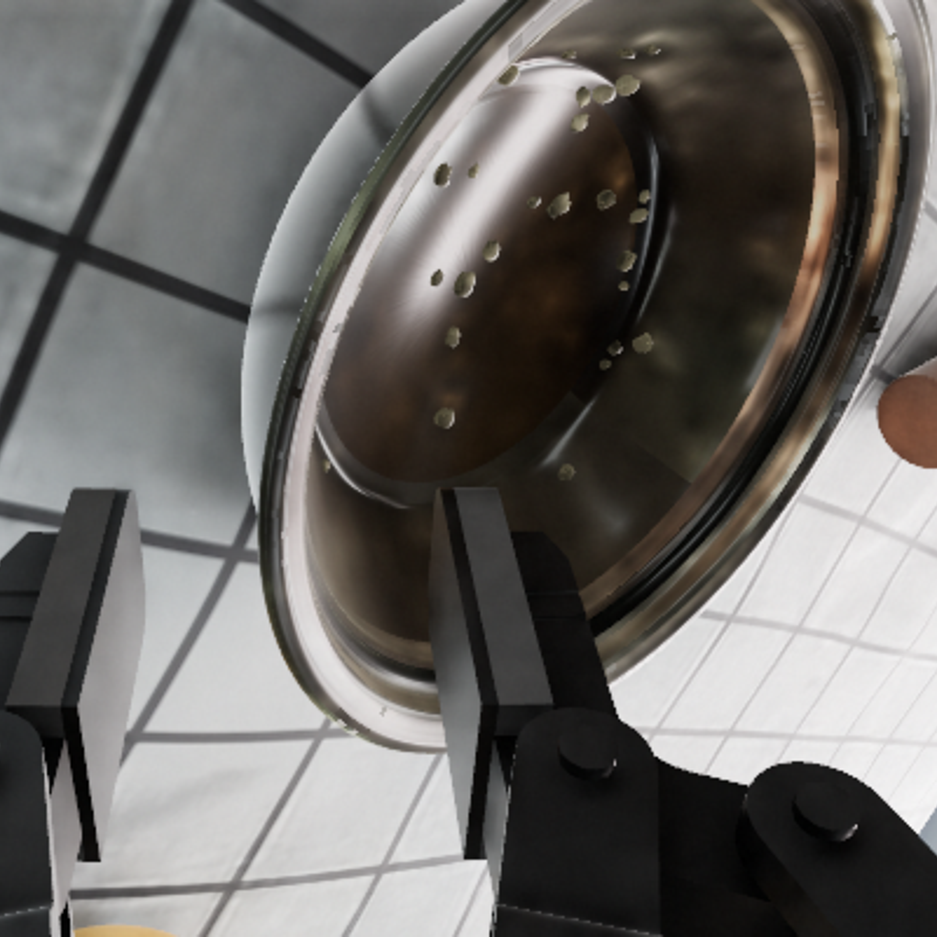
### fingertips to the brown wooden stick located at (x=924, y=411), forward component along the tool axis only?
around 0.156 metres

### Tell me how much farther the gripper must advance to line up with the spot at (x=535, y=237).
around 0.081 metres

### Robot, how far forward along the tool axis is the spot at (x=600, y=256) from your fingertips?
around 0.087 metres

### Does the extended centerline of the gripper come within 0.017 metres of the spot at (x=535, y=237)?
no

### what's the side-to-side gap from the fingers to the brown wooden stick located at (x=924, y=411)
right: 0.162 metres

